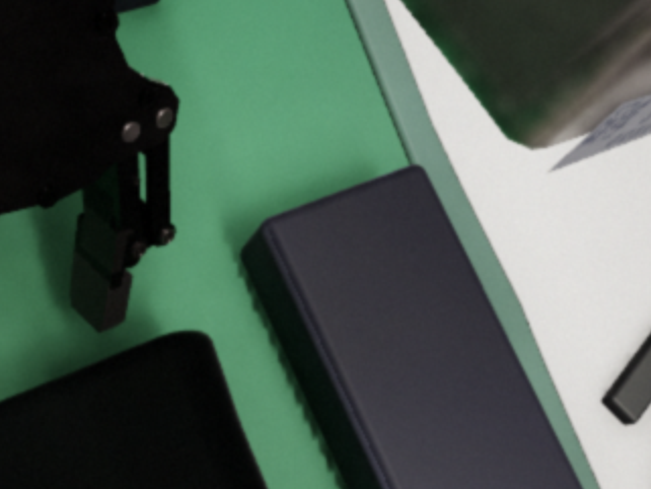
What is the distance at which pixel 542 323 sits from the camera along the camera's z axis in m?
0.338

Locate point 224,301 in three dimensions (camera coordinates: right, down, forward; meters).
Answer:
(-0.035, 0.020, 0.303)

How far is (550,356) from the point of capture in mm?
335

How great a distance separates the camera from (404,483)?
268 mm

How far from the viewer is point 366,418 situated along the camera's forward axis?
27.1 centimetres

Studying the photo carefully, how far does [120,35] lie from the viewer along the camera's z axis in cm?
32.2

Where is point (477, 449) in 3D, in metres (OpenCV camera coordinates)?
(0.047, 0.064, 0.280)

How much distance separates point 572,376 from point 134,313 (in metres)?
0.161

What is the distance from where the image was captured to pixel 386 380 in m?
0.277

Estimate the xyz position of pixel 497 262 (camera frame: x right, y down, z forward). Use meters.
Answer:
(0.063, 0.008, 0.342)

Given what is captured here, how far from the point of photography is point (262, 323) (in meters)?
0.305

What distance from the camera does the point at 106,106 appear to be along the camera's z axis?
0.210m

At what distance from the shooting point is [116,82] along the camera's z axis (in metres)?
0.208
